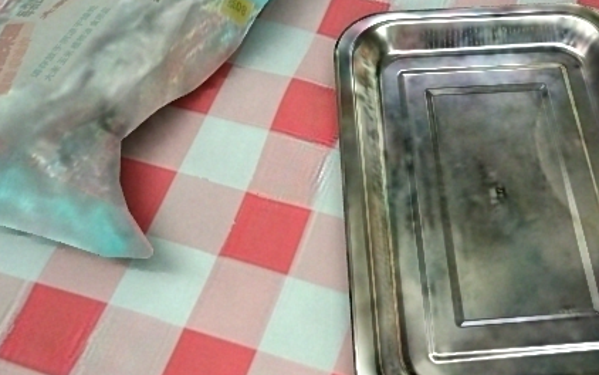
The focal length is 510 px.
Q: How far back from the lens is the silver metal tray at pixel (x=542, y=311)? Tell me briefly.
A: Depth: 24.2 cm.
Q: Distance between the spot at (x=561, y=73) and the spot at (x=102, y=139) please
Tell me briefly.
A: They're about 26.8 cm apart.
Q: Distance between the silver metal tray at pixel (x=542, y=311) and the spot at (x=443, y=40) please
Tell me briefly.
A: 18.1 cm
Q: Guess how far the spot at (x=561, y=73) is from the lens. Tell me briefly.
A: It's 30.8 cm away.
Q: Along the viewing direction, how far away is the spot at (x=207, y=0)? Tell me briefly.
A: The depth is 30.7 cm.
